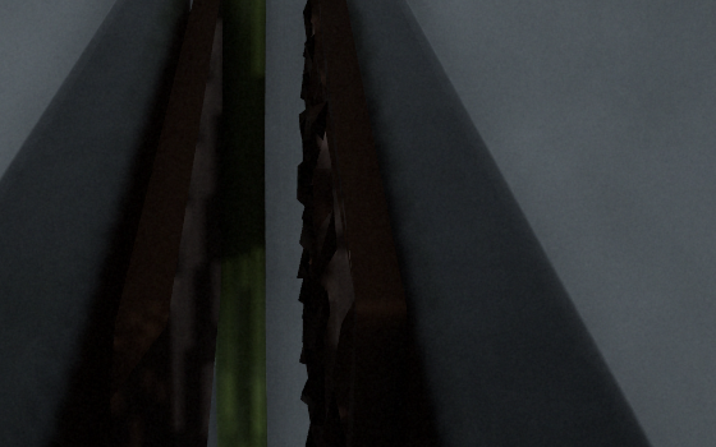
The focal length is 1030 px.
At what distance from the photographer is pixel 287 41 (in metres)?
0.109

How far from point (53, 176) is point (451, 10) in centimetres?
7.1

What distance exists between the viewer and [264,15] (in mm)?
80

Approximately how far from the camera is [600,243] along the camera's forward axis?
11.3 cm

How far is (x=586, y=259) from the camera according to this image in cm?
11.3

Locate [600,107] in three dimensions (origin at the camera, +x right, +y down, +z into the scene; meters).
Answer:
(0.026, -0.013, 0.112)

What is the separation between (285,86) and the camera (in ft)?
0.358

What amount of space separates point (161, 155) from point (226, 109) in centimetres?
2.9

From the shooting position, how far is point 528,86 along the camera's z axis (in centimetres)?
11.1

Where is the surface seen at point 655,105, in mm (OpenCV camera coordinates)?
(32, -13, 112)

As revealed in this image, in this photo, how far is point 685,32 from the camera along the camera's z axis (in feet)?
0.367

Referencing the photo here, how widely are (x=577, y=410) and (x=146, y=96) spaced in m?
0.032

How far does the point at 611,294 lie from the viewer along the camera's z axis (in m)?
0.114

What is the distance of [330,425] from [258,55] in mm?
43

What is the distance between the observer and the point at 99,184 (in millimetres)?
46

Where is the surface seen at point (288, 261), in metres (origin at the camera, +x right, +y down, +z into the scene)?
(-0.008, 0.004, 0.111)

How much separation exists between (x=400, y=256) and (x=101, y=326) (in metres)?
0.013
